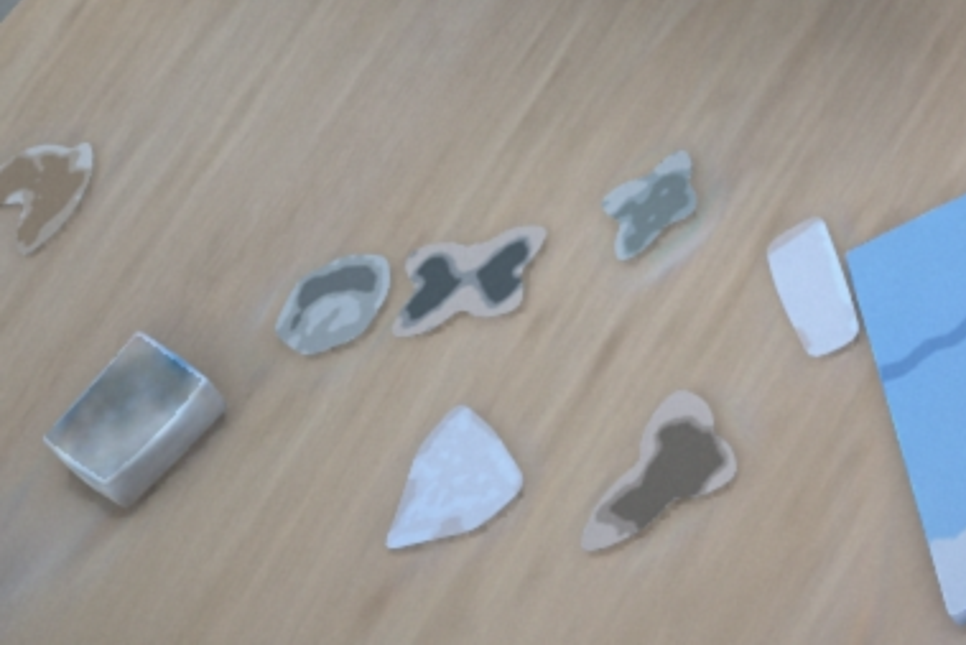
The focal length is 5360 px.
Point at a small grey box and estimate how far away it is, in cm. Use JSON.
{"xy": [123, 427], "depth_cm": 225.0}
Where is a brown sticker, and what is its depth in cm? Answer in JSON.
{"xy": [674, 429], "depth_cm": 211.4}
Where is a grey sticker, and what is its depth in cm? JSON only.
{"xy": [638, 228], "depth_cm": 220.0}
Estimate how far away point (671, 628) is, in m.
2.049
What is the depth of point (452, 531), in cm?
213.7
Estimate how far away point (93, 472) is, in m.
2.238
